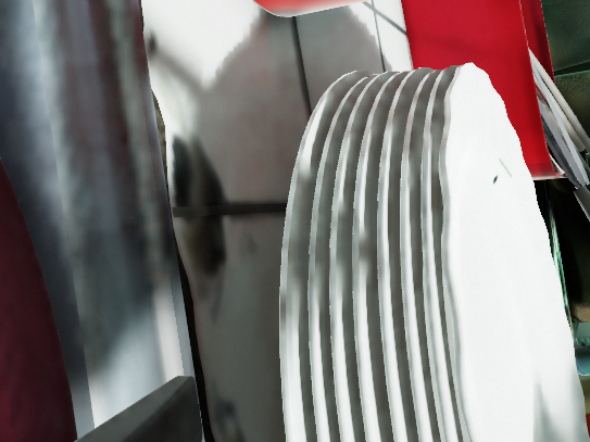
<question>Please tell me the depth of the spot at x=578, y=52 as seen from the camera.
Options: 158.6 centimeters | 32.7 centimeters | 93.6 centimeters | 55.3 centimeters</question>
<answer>55.3 centimeters</answer>
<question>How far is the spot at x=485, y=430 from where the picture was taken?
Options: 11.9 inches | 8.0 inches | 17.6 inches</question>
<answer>8.0 inches</answer>
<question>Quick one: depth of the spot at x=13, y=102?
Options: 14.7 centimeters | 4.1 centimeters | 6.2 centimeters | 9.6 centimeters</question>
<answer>14.7 centimeters</answer>
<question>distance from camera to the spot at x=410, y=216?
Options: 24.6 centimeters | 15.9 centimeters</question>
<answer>15.9 centimeters</answer>
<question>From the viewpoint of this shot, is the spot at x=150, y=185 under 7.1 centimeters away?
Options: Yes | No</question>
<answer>No</answer>
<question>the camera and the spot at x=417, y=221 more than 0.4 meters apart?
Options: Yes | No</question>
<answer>No</answer>
